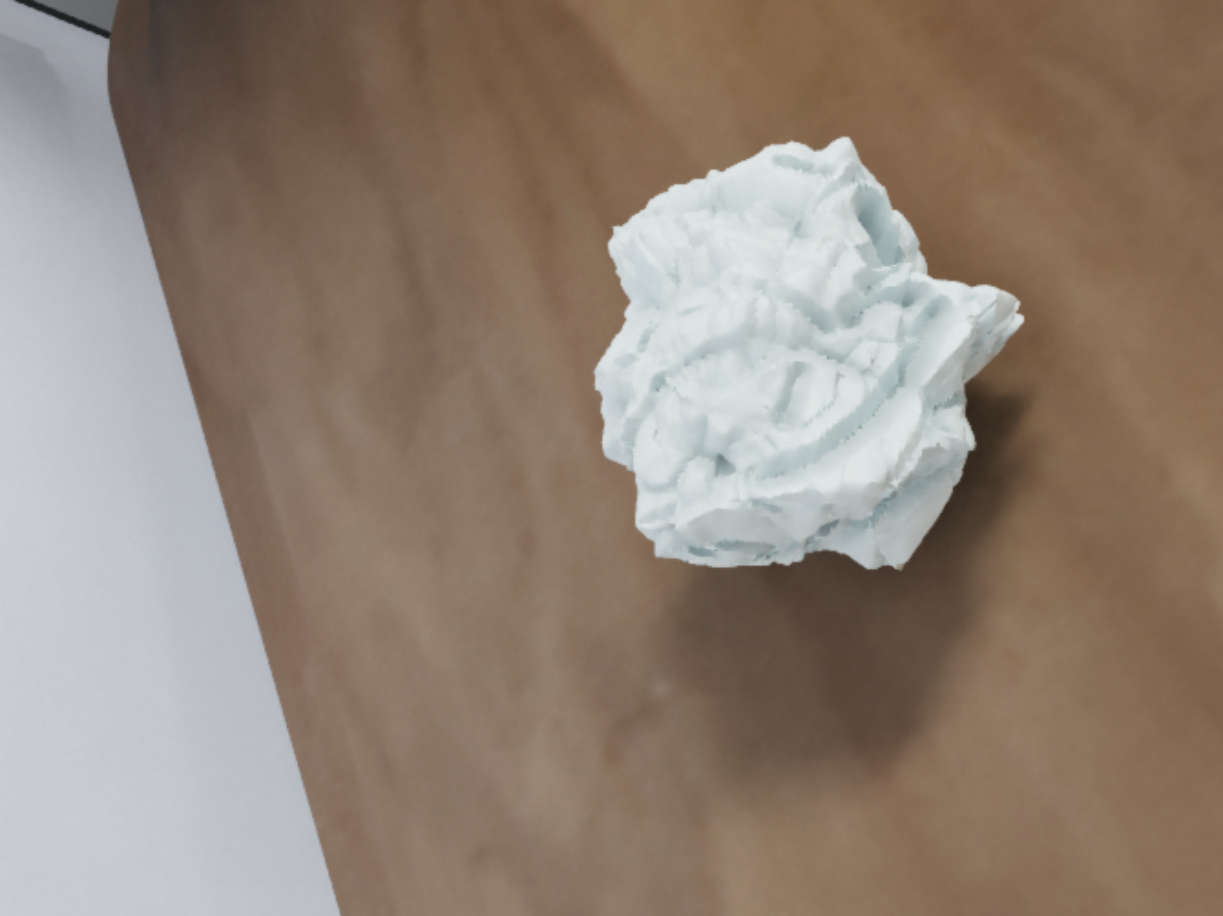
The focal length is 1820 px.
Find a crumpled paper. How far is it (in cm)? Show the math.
Location: (778, 278)
Edges: (805, 552), (813, 151)
Size in the image = sqrt((813 - 805)^2 + (552 - 151)^2) = 401 px
Actual size: about 6.1 cm
Depth = focal length * actual size / size in the image = 1820 * 6.1 / 401 = 27.7 cm
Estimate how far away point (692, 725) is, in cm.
34.4
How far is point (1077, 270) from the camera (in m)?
0.310
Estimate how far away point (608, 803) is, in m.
0.354
